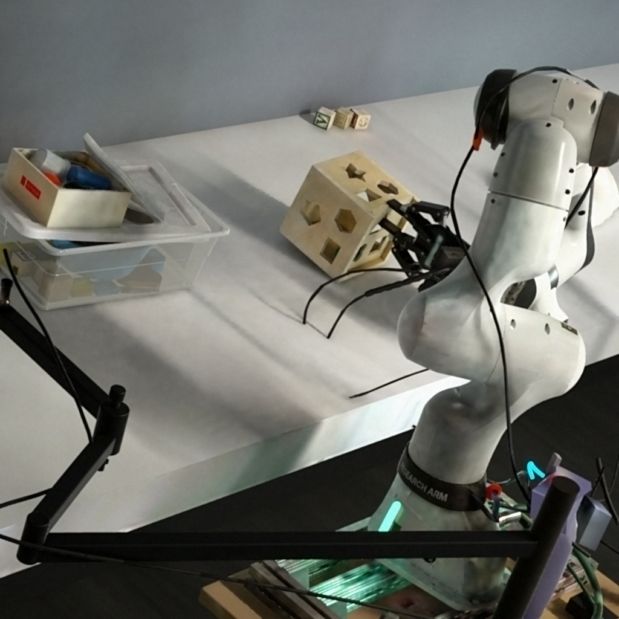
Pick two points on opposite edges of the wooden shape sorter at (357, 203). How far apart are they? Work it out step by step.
Real size ≈ 19.6 cm
Opposite edges: (310, 259), (385, 171)
Size in the image = √((385 - 310)² + (259 - 171)²) = 116 px
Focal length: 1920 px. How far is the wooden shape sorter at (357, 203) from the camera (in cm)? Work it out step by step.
Depth = focal length · real size / size in the image = 1920 · 19.6 / 116 = 324.4 cm
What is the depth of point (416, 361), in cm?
252.9
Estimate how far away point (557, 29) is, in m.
4.209
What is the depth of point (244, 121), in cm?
357.0
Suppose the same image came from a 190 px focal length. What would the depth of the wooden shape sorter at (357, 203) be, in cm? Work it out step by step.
Depth = focal length · real size / size in the image = 190 · 19.6 / 116 = 32.1 cm
